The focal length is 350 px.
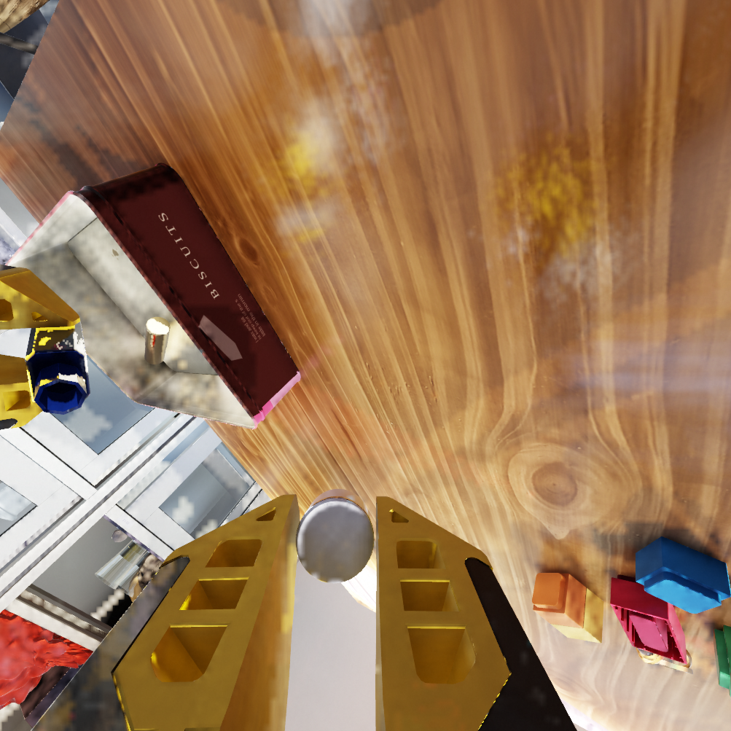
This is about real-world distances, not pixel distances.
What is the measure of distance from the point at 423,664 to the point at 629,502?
201 millimetres

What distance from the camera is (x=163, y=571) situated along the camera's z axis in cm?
7.6

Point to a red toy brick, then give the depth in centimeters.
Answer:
(644, 623), 24.2 centimeters

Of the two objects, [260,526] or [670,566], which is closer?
[260,526]

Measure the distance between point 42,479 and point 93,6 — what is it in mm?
1068

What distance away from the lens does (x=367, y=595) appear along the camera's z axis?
742 millimetres

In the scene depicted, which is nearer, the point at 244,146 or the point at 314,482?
the point at 244,146

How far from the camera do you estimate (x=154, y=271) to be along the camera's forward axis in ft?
0.679

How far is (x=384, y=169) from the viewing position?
154 mm

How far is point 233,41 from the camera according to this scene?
150 millimetres

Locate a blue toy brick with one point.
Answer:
[654,565]

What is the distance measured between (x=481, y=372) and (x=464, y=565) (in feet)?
0.449

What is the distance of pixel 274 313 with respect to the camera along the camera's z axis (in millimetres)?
262

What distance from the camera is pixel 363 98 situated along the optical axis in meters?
0.140

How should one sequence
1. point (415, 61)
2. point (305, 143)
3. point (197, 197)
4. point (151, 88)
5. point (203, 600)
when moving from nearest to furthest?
point (203, 600), point (415, 61), point (305, 143), point (151, 88), point (197, 197)

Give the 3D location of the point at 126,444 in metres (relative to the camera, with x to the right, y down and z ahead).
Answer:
(-0.699, 0.231, 1.005)

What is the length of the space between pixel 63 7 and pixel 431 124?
0.213 m

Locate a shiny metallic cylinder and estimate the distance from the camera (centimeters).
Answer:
[157, 324], 34.8 centimeters

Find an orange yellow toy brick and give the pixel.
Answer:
(574, 607)

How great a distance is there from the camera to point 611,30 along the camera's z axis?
0.324 ft

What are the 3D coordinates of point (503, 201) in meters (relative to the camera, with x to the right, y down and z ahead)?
(0.055, -0.066, 0.139)

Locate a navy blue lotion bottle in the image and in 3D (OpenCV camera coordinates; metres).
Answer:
[57, 352], at (-0.140, -0.006, 0.156)
